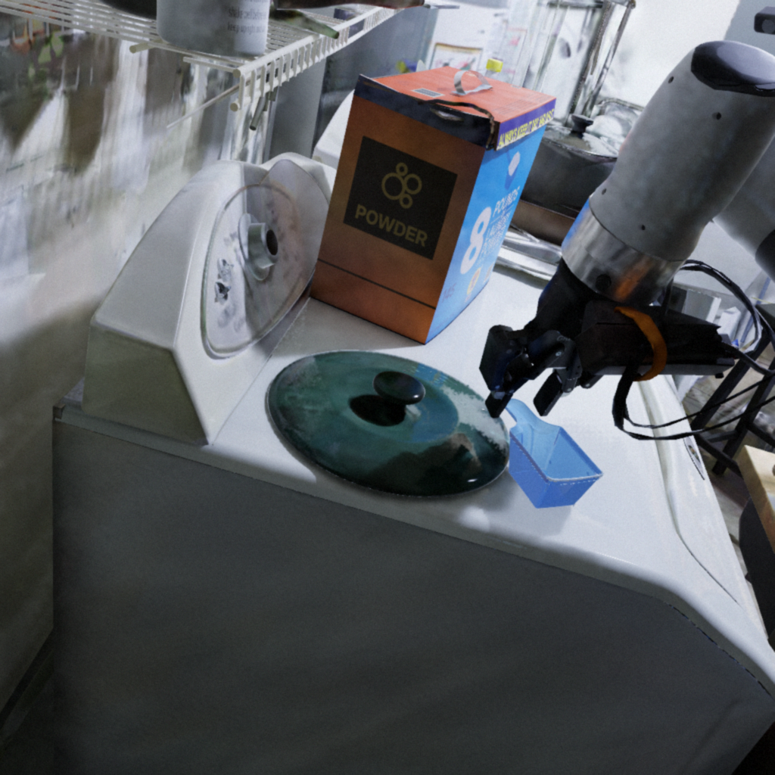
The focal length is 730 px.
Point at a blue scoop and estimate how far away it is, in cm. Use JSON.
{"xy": [549, 464], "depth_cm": 70.9}
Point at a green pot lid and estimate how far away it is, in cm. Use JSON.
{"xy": [363, 412], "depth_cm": 70.7}
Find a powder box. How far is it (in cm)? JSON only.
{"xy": [393, 266], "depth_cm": 86.3}
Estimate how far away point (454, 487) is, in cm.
64.9
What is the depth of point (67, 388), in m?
1.194
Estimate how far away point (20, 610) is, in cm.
122.9
